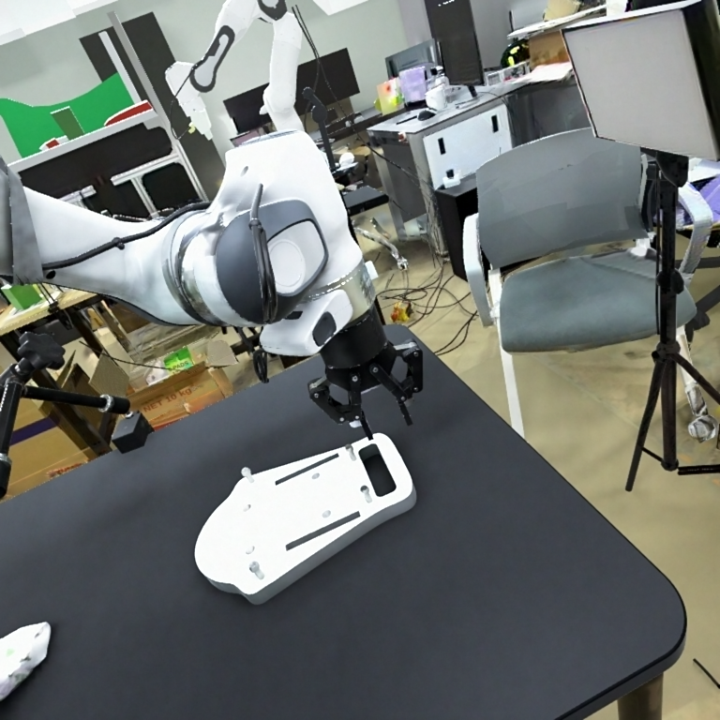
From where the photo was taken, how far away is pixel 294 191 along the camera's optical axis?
0.391 meters

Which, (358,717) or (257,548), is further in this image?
(257,548)

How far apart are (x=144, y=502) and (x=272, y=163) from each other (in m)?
0.586

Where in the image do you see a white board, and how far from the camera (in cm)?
[316, 497], 60.3 cm

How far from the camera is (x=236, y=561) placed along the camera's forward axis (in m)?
0.561

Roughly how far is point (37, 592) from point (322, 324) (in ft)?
1.916

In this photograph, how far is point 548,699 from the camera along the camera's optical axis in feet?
1.230

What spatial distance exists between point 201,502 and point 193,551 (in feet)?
0.289

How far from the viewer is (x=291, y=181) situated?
388 mm

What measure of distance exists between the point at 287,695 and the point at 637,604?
12.68 inches

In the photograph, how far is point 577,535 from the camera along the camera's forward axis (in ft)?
1.560

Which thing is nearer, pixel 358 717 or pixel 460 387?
pixel 358 717

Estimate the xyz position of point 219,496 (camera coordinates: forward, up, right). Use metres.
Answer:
(0.697, -0.199, -0.205)

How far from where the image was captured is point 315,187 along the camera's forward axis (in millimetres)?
405

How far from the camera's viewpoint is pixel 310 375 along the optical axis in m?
0.892

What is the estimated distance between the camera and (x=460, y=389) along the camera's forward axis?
71.8 cm

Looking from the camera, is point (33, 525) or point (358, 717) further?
point (33, 525)

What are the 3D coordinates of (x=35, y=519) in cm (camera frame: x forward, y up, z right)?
(80.0, -26.8, -54.4)
